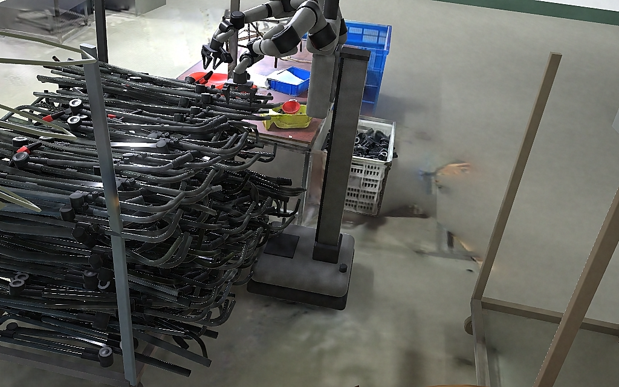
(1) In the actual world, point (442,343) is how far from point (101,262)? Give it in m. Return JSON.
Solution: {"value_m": 1.61}
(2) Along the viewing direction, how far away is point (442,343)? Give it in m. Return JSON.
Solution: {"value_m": 2.70}
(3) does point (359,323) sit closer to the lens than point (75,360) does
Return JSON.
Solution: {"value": false}
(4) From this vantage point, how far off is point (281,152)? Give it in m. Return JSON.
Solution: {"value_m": 4.31}
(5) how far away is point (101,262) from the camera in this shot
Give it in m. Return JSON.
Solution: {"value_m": 1.92}
